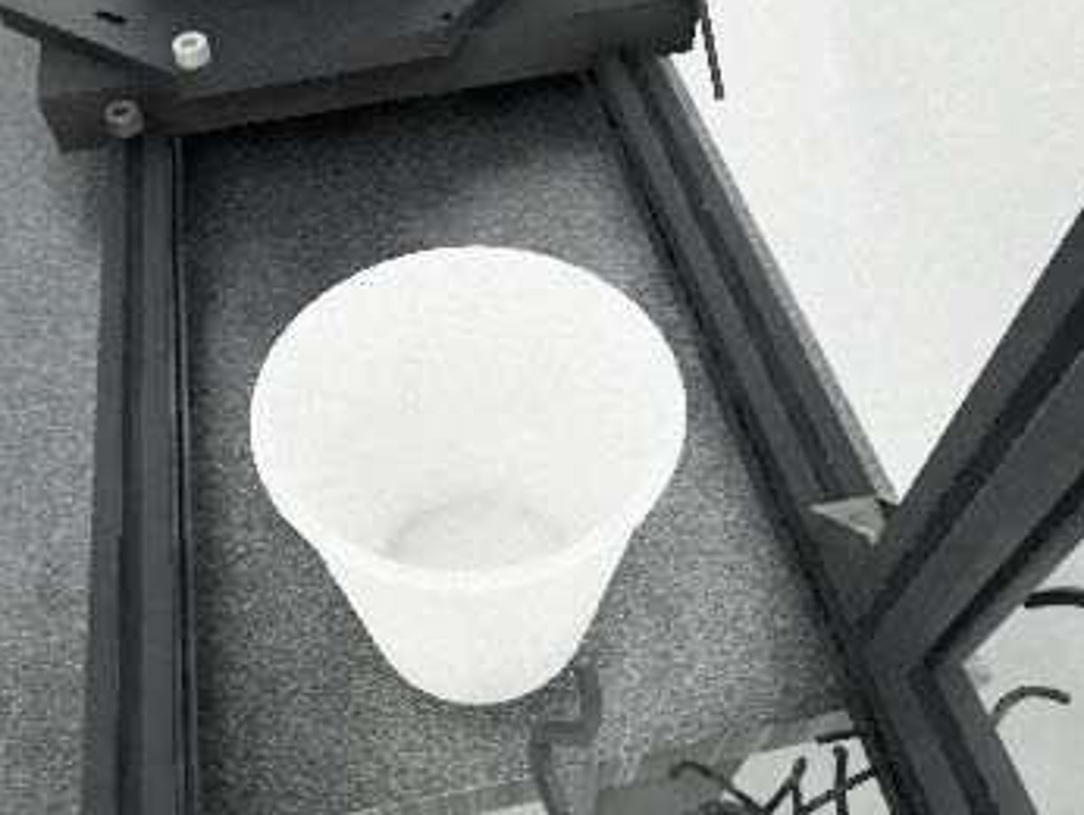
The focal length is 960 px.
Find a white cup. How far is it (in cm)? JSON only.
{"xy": [512, 409], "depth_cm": 22.0}
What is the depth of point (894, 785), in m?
0.203
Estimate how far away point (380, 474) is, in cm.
22.5
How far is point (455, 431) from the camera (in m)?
0.228
